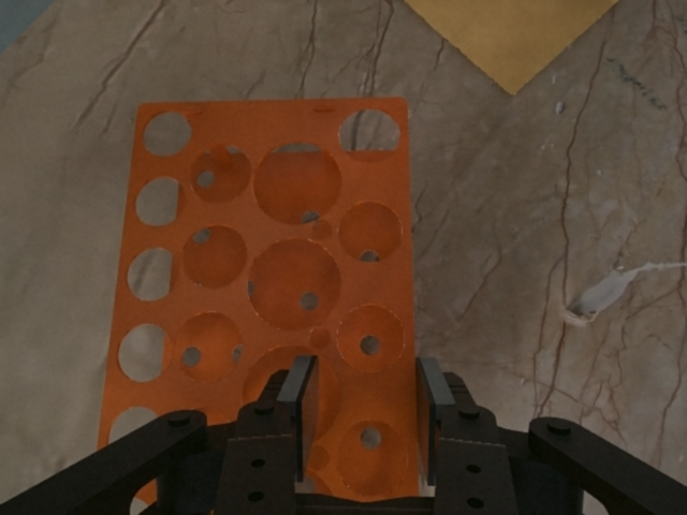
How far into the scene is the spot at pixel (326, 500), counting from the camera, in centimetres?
8.2 centimetres from the camera.
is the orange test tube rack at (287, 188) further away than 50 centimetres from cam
Nope
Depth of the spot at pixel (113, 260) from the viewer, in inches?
Maybe 10.3 inches.
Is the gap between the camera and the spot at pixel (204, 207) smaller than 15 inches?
Yep
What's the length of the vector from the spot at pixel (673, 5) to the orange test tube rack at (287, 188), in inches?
It comes to 10.9 inches.
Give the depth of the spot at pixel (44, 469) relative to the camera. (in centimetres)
It's about 23.4 centimetres away.
